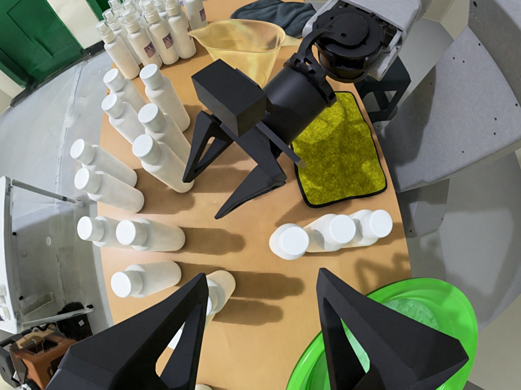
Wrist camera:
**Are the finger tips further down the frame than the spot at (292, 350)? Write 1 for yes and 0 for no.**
0.

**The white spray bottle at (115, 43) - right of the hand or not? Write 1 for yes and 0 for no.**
0

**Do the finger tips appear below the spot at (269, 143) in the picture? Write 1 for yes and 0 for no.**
1.

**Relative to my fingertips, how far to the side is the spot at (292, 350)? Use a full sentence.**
Relative to the jaws, the side-to-side position of the spot at (292, 350) is 4.5 cm to the right.

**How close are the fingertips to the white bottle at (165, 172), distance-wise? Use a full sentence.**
The distance separating the white bottle at (165, 172) from the fingertips is 18.7 cm.

